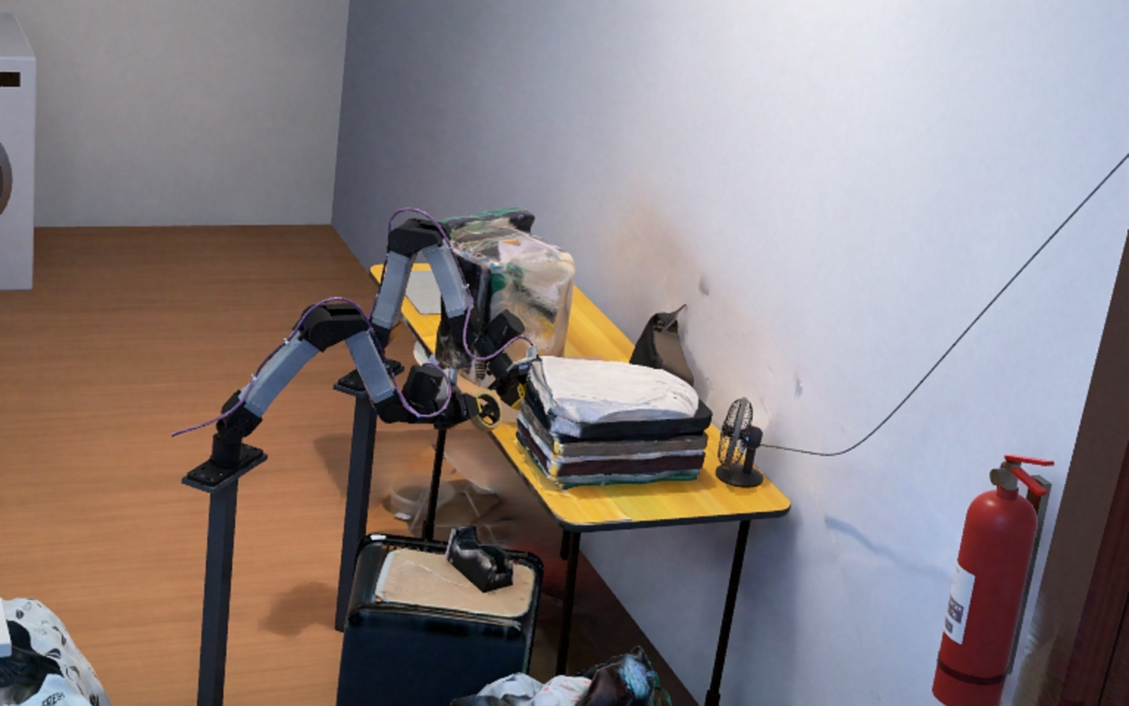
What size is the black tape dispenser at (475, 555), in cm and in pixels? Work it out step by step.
Real size ≈ 17.1 cm
Edge pixels: (451, 533), (509, 586)
Size in pixels = √((509 - 451)² + (586 - 533)²) = 79 px
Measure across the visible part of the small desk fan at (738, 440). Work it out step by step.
Real size ≈ 20.4 cm
Edge pixels: (738, 398), (738, 486)
Size in pixels = 486 - 398 = 88 px
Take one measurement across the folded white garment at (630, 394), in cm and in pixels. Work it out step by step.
Real size ≈ 36.7 cm
Edge pixels: (535, 386), (698, 400)
Size in pixels = √((698 - 535)² + (400 - 386)²) = 164 px
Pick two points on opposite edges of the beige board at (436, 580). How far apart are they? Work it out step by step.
Real size ≈ 32.3 cm
Edge pixels: (380, 573), (532, 594)
Size in pixels = √((532 - 380)² + (594 - 573)²) = 153 px
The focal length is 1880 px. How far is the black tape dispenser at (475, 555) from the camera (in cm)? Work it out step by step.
Distance from the camera = focal length × real size / size in pixels = 1880 × 17.1 / 79 = 406.9 cm
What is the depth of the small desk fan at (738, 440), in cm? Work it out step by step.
Distance from the camera = focal length × real size / size in pixels = 1880 × 20.4 / 88 = 435.8 cm
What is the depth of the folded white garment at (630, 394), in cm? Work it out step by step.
Distance from the camera = focal length × real size / size in pixels = 1880 × 36.7 / 164 = 420.7 cm
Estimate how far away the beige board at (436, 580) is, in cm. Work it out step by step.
Distance from the camera = focal length × real size / size in pixels = 1880 × 32.3 / 153 = 396.9 cm
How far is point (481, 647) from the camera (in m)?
3.903
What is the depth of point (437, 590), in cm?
395.8
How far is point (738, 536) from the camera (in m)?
4.357
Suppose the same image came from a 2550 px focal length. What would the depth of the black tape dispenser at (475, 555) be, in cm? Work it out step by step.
Distance from the camera = focal length × real size / size in pixels = 2550 × 17.1 / 79 = 552.0 cm
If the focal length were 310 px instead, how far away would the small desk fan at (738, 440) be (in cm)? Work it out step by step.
Distance from the camera = focal length × real size / size in pixels = 310 × 20.4 / 88 = 71.9 cm
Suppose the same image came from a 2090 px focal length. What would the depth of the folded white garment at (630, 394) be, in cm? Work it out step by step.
Distance from the camera = focal length × real size / size in pixels = 2090 × 36.7 / 164 = 467.7 cm
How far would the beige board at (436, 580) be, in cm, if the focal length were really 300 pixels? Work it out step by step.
Distance from the camera = focal length × real size / size in pixels = 300 × 32.3 / 153 = 63.3 cm
